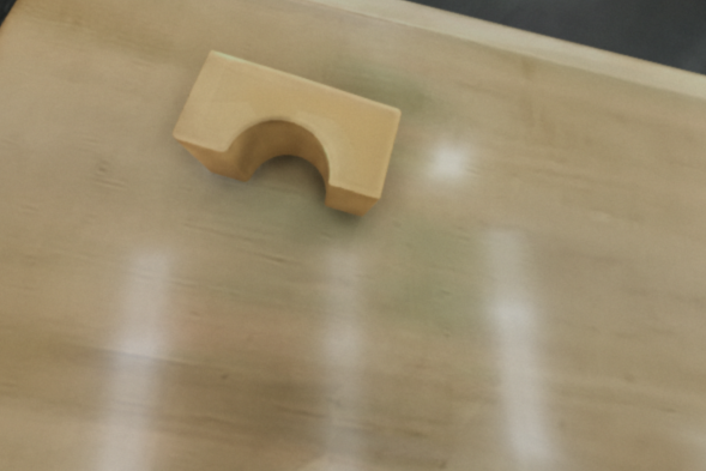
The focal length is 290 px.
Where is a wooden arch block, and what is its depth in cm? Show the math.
Location: (288, 115)
Edges: (185, 103), (388, 164)
Size in pixels = √((388 - 185)² + (164 - 103)²) = 212 px
Actual size ≈ 7.5 cm
Depth = focal length × actual size / size in pixels = 290 × 7.5 / 212 = 10.3 cm
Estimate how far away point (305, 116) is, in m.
0.107
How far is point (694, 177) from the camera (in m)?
0.165
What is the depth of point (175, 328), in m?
0.119
